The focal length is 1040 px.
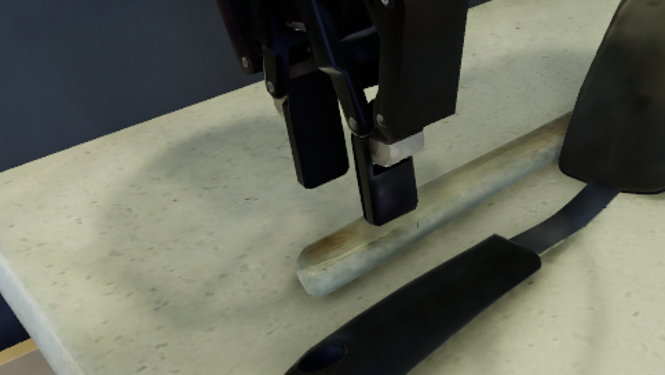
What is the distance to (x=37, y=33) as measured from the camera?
55.2 cm

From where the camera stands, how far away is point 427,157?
1.649 ft

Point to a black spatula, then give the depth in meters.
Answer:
(656, 82), 0.461 meters

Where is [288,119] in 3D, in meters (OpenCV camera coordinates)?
(-0.017, -0.027, 0.416)

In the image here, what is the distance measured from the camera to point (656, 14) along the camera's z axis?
48.2 cm

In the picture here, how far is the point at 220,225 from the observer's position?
0.478m

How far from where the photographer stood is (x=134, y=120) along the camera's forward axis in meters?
0.594

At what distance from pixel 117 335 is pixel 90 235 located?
8.8cm

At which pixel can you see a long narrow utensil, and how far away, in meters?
[471,189], 0.446 meters

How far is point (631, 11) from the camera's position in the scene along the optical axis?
1.620ft

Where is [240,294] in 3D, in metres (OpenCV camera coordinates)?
(-0.036, 0.042, 0.426)

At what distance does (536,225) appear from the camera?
0.424 meters

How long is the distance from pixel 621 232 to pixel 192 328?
0.571 ft

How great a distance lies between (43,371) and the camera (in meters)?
0.566
